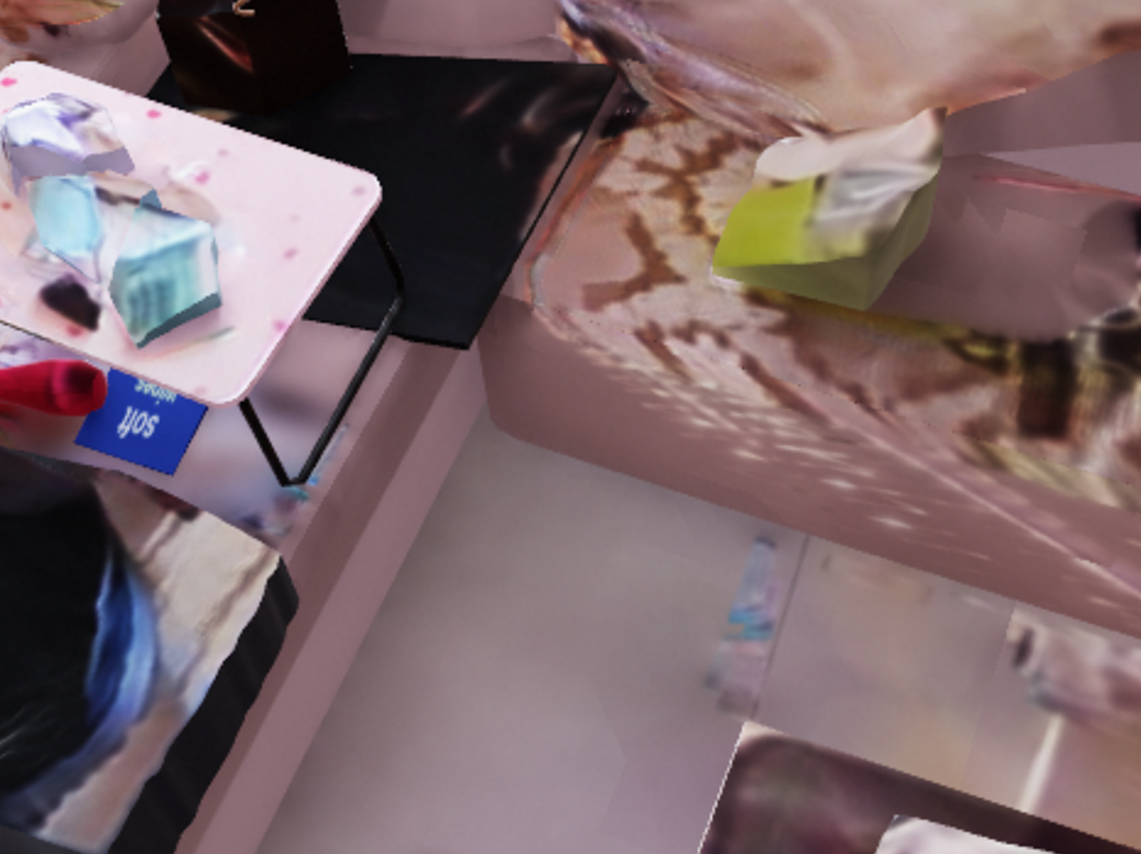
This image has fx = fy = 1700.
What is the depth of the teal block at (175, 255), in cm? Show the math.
True size ≈ 15.1 cm
Edges: (108, 292), (215, 235)
Size in pixels = √((215 - 108)² + (292 - 235)²) = 121 px
Distance from the camera = focal length × true size / size in pixels = 1700 × 15.1 / 121 = 212.1 cm
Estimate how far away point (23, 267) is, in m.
2.17
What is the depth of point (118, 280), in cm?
213.0
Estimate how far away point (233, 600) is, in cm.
205.5
